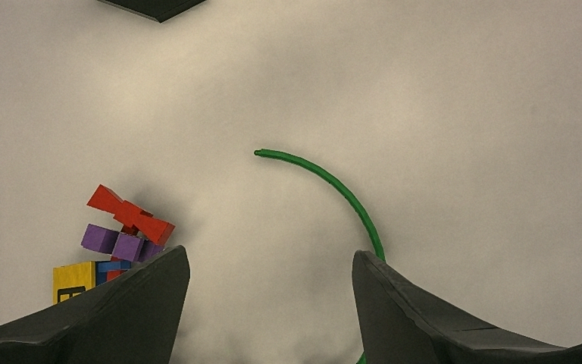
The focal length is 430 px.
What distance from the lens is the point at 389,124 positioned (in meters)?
0.26

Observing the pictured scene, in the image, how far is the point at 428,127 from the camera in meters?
0.26

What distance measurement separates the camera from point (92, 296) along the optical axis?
98 millimetres

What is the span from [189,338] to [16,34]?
240 millimetres

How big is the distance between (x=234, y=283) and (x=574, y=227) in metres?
0.20

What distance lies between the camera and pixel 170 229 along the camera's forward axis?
247mm

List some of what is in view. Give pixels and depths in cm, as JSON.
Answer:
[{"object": "lei", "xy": [114, 246], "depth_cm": 23.4}]

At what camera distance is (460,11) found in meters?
0.26

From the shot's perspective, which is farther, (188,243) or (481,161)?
(188,243)

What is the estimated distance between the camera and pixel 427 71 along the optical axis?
0.850 feet

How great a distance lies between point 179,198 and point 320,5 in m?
0.15

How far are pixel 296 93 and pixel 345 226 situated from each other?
0.09m

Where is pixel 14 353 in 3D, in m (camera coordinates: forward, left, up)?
(0.065, 0.042, -0.026)

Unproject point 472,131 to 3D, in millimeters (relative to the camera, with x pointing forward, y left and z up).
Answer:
(255, -109, 30)

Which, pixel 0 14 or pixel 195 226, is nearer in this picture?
pixel 195 226

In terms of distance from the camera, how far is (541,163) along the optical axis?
249 mm

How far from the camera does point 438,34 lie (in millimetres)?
259

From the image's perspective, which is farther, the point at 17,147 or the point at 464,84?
the point at 17,147
